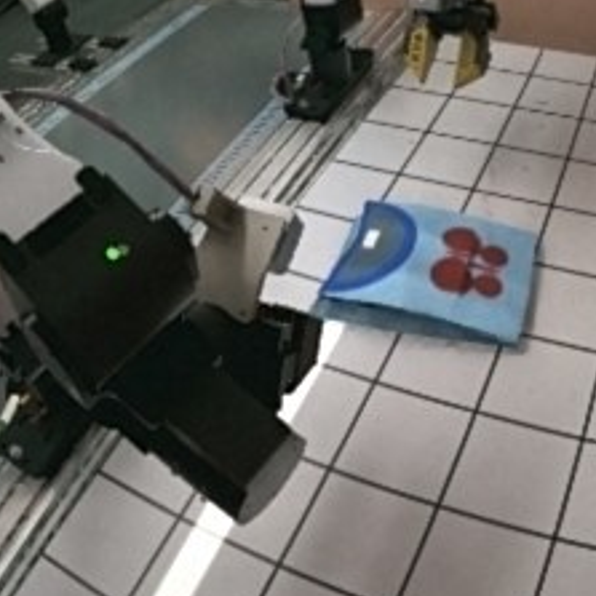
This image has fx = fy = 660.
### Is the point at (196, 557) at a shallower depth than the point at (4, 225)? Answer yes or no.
No

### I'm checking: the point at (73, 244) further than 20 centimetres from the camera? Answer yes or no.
Yes

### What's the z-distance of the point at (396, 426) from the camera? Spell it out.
Fifty-nine centimetres

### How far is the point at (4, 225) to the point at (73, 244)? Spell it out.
Three centimetres

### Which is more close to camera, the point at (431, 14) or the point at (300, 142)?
The point at (431, 14)

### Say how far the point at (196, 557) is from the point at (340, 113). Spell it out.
Sixty-six centimetres

